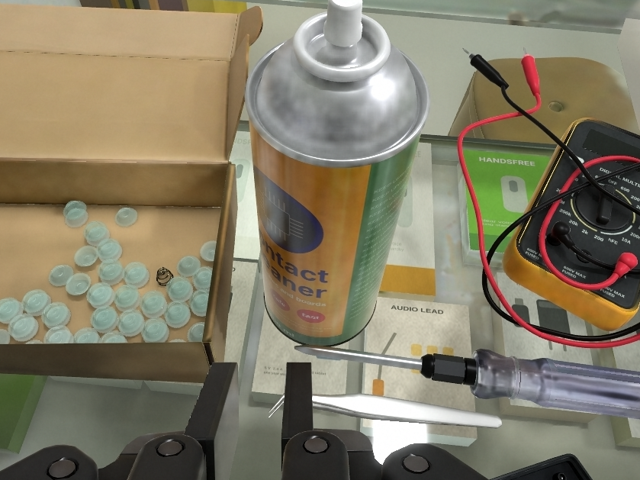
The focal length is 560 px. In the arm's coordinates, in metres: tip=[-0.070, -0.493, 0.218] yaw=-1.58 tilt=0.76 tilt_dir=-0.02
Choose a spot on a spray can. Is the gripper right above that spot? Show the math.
Spray can: pixel (318, 274)
Going straight down, the gripper lands: below the image
Gap right in the image ≈ 0.016 m
Gap up in the image ≈ 0.066 m
Image right, in the arm's axes = (cos(yaw), sin(yaw)) = (cos(-1.58), sin(-1.58)) = (-0.009, -1.000)
Image up, in the arm's axes = (-sin(yaw), cos(yaw)) = (1.000, -0.009)
Move = gap right × image right + gap up × image up = 0.016 × (-0.009, -1.000) + 0.066 × (1.000, -0.009) = (0.066, -0.017) m
Target = tip + move = (-0.070, -0.493) + (0.066, -0.017) = (-0.004, -0.510) m
Distance to move = √(0.066² + (-0.017)²) = 0.068 m
Lined up (within 0.02 m)? 0.068 ≥ 0.02, so no
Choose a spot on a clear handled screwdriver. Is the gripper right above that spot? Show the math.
Clear handled screwdriver: pixel (486, 376)
Going straight down, the gripper lands: below the image
Gap right in the image ≈ 0.099 m
Gap up in the image ≈ 0.042 m
Image right, in the arm's axes = (cos(yaw), sin(yaw)) = (cos(-1.58), sin(-1.58)) = (-0.009, -1.000)
Image up, in the arm's axes = (-sin(yaw), cos(yaw)) = (1.000, -0.009)
Move = gap right × image right + gap up × image up = 0.099 × (-0.009, -1.000) + 0.042 × (1.000, -0.009) = (0.041, -0.099) m
Target = tip + move = (-0.070, -0.493) + (0.041, -0.099) = (-0.029, -0.592) m
Distance to move = √(0.041² + (-0.099)²) = 0.107 m
Lined up (within 0.02 m)? 0.107 ≥ 0.02, so no
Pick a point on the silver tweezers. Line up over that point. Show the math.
Silver tweezers: pixel (371, 405)
Going straight down, the gripper lands: below the image
Gap right in the image ≈ 0.045 m
Gap up in the image ≈ 0.032 m
Image right, in the arm's axes = (cos(yaw), sin(yaw)) = (cos(-1.58), sin(-1.58)) = (-0.009, -1.000)
Image up, in the arm's axes = (-sin(yaw), cos(yaw)) = (1.000, -0.009)
Move = gap right × image right + gap up × image up = 0.045 × (-0.009, -1.000) + 0.032 × (1.000, -0.009) = (0.032, -0.045) m
Target = tip + move = (-0.070, -0.493) + (0.032, -0.045) = (-0.038, -0.538) m
Distance to move = √(0.032² + (-0.045)²) = 0.055 m
Lined up before the move (within 0.02 m)? 0.055 ≥ 0.02, so no
